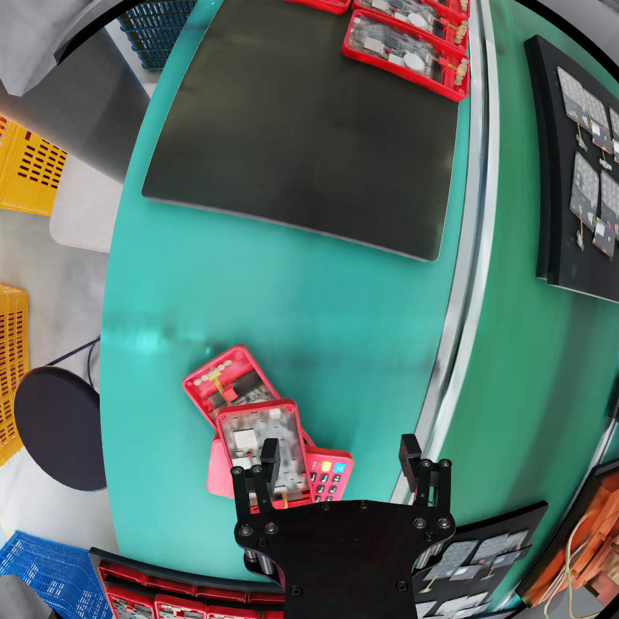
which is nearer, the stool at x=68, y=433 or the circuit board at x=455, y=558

circuit board

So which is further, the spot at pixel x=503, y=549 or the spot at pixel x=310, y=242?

spot at pixel x=503, y=549

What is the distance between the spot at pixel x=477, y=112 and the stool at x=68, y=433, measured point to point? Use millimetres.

893

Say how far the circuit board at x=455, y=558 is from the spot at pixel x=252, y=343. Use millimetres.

418

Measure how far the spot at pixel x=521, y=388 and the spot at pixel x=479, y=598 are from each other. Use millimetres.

460

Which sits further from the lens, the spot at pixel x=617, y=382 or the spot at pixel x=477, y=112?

spot at pixel x=617, y=382

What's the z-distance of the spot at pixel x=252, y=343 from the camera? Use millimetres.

254

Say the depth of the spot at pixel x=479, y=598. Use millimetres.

357

